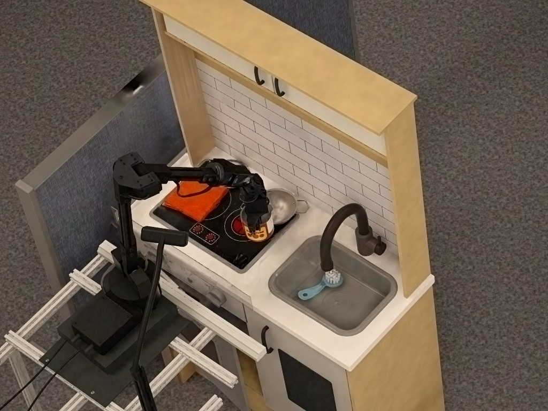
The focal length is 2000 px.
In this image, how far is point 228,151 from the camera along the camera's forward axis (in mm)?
4432

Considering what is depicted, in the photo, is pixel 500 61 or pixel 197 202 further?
pixel 500 61

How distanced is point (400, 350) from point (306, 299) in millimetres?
226

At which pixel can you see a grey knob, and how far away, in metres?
(218, 298), 4.266 metres

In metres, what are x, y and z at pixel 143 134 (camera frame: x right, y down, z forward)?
(-0.291, -0.158, 4.442)

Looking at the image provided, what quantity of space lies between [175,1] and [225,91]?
346mm

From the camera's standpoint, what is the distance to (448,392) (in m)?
4.745

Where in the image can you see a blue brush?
(333, 281)

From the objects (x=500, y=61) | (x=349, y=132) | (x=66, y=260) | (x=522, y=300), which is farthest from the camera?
(x=500, y=61)

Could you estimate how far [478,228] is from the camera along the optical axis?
16.517 feet

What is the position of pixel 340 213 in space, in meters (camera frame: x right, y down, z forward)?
(0.135, 0.017, 4.056)

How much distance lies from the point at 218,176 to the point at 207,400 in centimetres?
99.8

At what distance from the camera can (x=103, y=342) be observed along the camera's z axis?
4018 millimetres

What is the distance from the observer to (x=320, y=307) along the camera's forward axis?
423.2cm

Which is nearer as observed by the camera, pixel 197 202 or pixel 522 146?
pixel 197 202

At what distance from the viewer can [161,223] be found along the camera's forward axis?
14.242 ft

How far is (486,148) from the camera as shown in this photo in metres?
5.191

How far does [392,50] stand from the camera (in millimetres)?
5444

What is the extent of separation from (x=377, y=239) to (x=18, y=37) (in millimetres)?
1822
